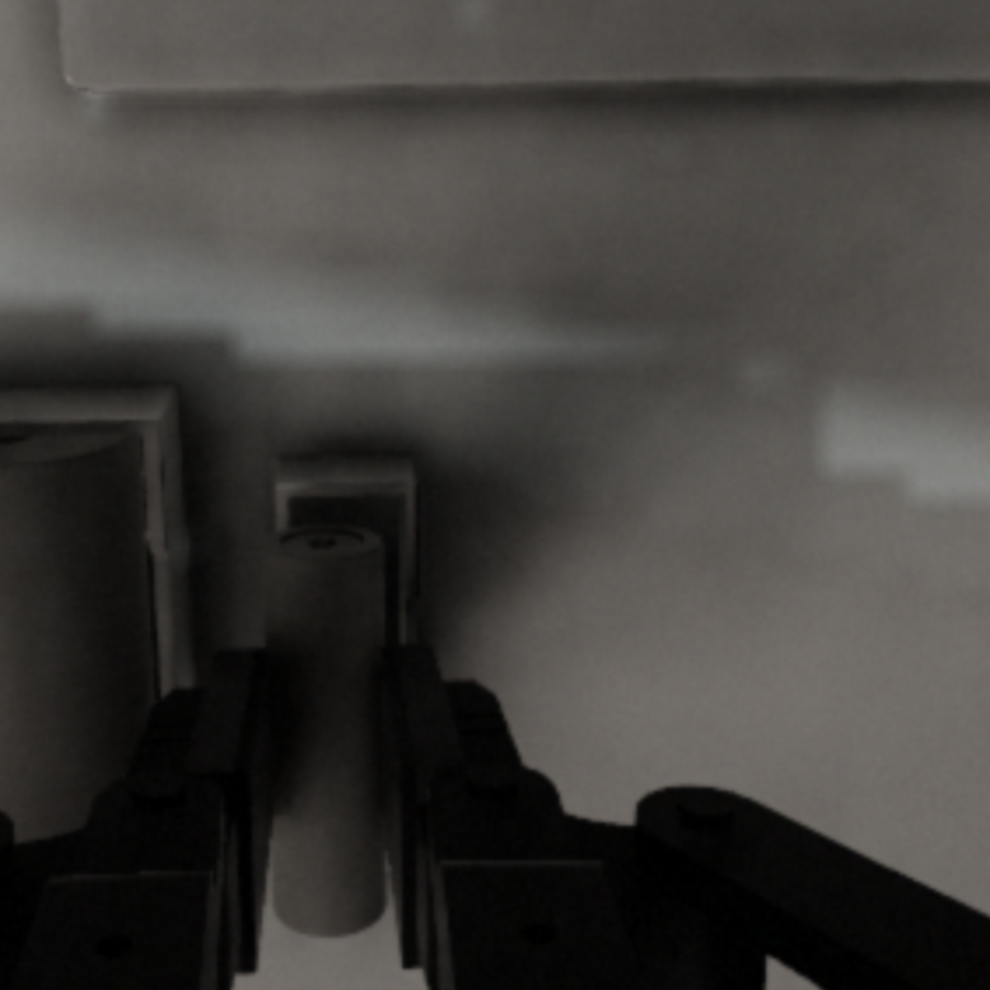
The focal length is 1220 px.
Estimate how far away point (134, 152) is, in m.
0.16
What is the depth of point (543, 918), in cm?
8.4
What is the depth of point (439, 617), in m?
0.17
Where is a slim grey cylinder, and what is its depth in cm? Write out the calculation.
Position in the image: (334, 694)
Edges: (322, 525), (327, 937)
Apparent span = sqrt((327 - 322)^2 + (937 - 525)^2) = 412 px
Real span ≈ 5.2 cm
Depth = focal length * real span / apparent span = 1220 * 5.2 / 412 = 15.4 cm
